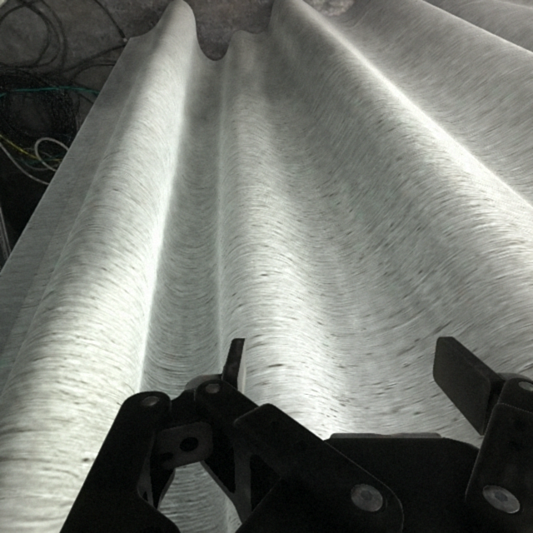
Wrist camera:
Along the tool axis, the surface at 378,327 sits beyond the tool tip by 16.2 centimeters.
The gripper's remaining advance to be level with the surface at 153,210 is 18.1 centimeters.
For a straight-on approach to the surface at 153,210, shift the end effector 14.4 centimeters left and 5.2 centimeters up.
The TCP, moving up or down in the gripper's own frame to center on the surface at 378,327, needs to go 6.2 centimeters down.
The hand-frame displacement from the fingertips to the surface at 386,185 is 10.6 centimeters right, 7.6 centimeters up and 26.0 centimeters forward.
